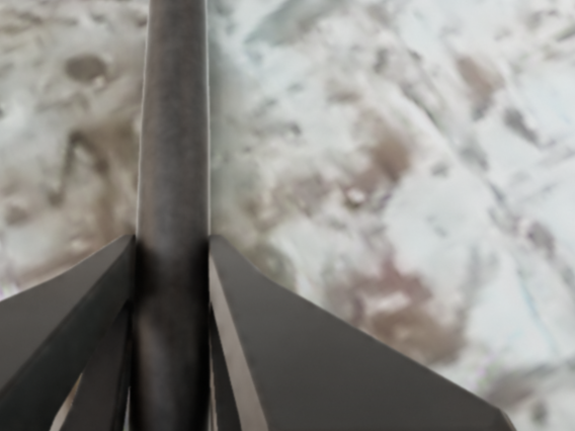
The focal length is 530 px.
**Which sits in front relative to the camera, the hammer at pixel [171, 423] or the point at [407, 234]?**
the hammer at pixel [171, 423]

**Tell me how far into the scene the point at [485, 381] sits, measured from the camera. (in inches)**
5.3 inches

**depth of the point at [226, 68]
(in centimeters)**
14.3 centimeters

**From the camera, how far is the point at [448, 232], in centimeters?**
14.1 centimeters

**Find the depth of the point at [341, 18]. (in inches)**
5.9 inches

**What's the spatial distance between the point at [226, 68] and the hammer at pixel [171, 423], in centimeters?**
9.1 centimeters

